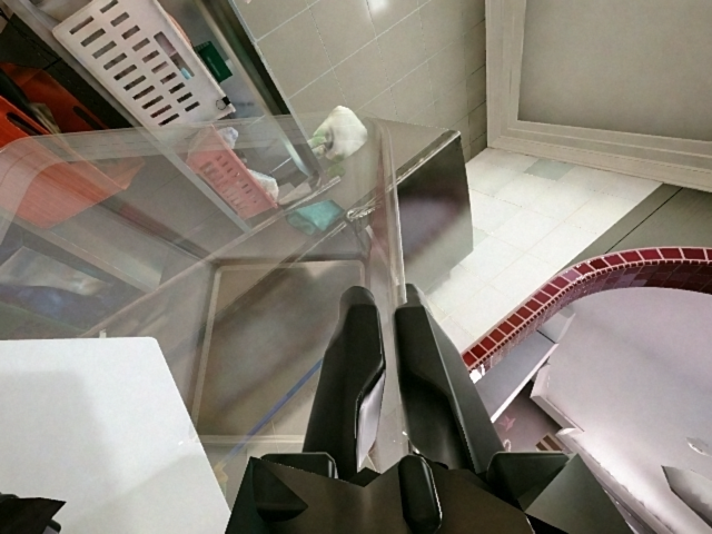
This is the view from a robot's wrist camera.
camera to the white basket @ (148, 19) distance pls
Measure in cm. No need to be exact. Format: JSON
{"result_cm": 48}
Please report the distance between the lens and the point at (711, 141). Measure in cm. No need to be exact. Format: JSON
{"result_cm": 98}
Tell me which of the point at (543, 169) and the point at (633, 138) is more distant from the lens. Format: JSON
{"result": "point at (543, 169)"}
